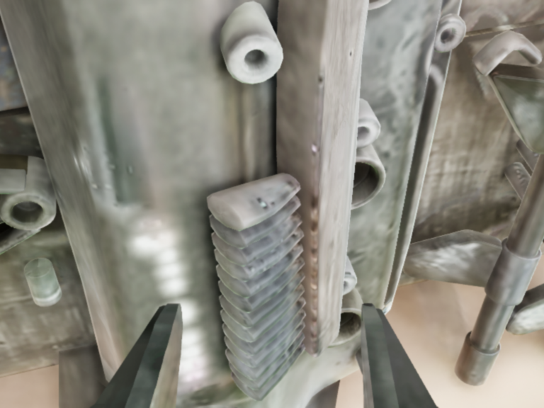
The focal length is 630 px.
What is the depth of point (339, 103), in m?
0.17
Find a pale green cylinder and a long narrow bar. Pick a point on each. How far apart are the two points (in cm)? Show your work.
Pale green cylinder: pixel (40, 280), depth ~ 25.6 cm
Long narrow bar: pixel (298, 211), depth ~ 18.8 cm
Gap across the image ~ 10.7 cm
Depth gap = 25.6 - 18.8 = 6.8 cm
Straight-line distance = sqrt(gap across the image**2 + depth gap**2) = sqrt(10.7**2 + 6.8**2) = 12.7 cm
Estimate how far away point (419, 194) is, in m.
0.27
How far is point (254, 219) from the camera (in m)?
0.16
